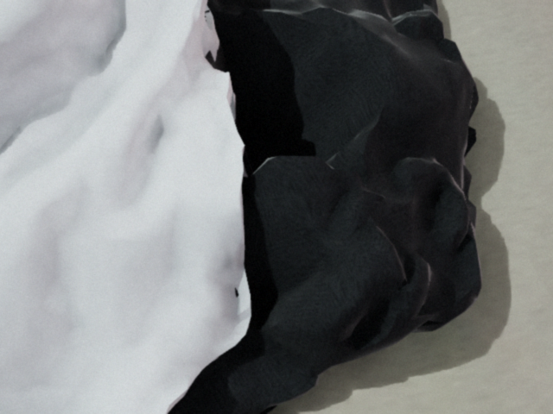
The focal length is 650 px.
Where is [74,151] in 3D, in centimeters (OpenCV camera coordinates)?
(-7.3, -2.0, 23.6)

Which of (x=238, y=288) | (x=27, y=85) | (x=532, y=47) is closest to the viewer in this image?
(x=27, y=85)

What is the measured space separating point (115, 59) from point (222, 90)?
43mm

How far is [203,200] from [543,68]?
252 millimetres

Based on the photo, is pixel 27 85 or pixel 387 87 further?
pixel 387 87

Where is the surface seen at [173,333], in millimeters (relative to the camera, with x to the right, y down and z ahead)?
(-39, 47, 244)

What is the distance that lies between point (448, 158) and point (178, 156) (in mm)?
138

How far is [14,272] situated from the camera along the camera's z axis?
0.224 metres

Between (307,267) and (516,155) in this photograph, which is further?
(516,155)

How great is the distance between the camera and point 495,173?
1.147 feet

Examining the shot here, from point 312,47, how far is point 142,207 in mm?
114

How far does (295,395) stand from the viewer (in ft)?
0.867

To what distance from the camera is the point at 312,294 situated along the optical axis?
236mm

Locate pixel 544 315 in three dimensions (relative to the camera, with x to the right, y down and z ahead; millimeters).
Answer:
(127, 51, 311)

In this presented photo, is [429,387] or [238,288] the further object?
[429,387]

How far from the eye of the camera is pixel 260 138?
1.071ft

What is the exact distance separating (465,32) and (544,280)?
167 mm

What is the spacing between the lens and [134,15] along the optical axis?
25.3 centimetres

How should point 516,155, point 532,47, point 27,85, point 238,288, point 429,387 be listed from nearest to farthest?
point 27,85, point 238,288, point 429,387, point 516,155, point 532,47

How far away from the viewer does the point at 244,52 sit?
0.310 meters

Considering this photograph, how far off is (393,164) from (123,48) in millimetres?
119

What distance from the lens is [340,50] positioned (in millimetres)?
287

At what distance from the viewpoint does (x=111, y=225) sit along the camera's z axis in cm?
23.4
